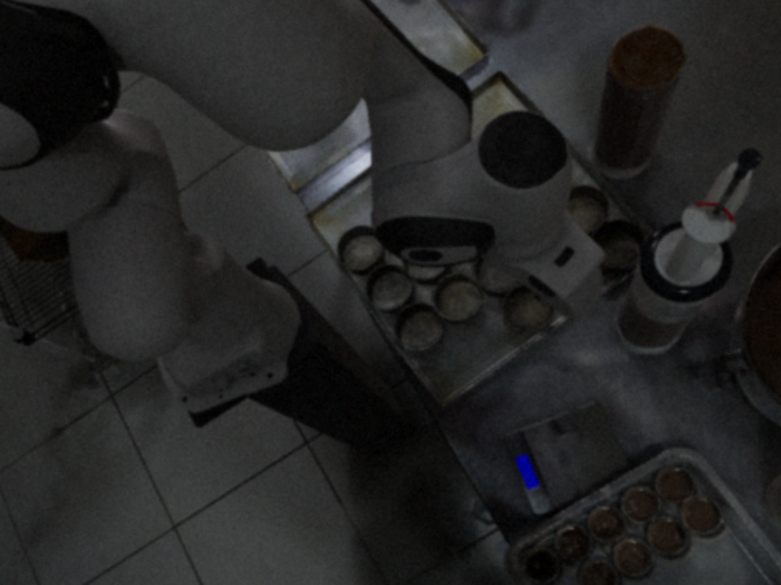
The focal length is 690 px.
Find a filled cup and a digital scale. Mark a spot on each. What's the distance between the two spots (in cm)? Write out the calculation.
Filled cup: pixel (668, 533), depth ≈ 79.5 cm
Digital scale: pixel (560, 449), depth ≈ 84.5 cm
Difference in the image plane ≈ 14.4 cm
Depth difference = 84.5 - 79.5 = 5.0 cm
Straight-line distance = √(difference in the image plane² + depth difference²) = √(14.4² + 5.0²) = 15.2 cm
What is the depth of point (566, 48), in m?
0.962
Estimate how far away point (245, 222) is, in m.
2.088
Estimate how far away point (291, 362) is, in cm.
96.0
